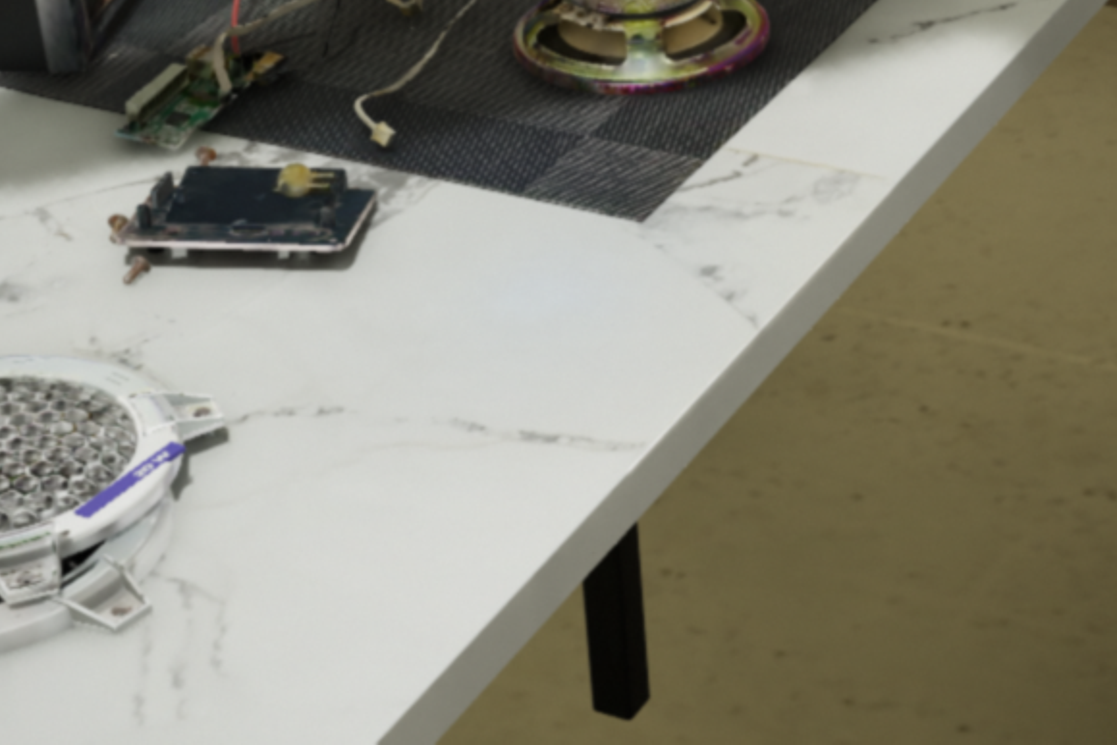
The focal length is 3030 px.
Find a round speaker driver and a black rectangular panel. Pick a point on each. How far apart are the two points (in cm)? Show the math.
Round speaker driver: pixel (695, 31), depth ≈ 106.1 cm
Black rectangular panel: pixel (251, 207), depth ≈ 97.0 cm
Difference in the image plane ≈ 15.9 cm
Depth difference = 106.1 - 97.0 = 9.1 cm
Total distance = sqrt(difference in the image plane^2 + depth difference^2) = sqrt(15.9^2 + 9.1^2) = 18.3 cm
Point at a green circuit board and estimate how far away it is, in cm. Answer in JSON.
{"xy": [155, 116], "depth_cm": 104.2}
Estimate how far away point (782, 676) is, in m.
2.04
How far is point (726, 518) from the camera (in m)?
2.21
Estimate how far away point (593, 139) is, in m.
1.01
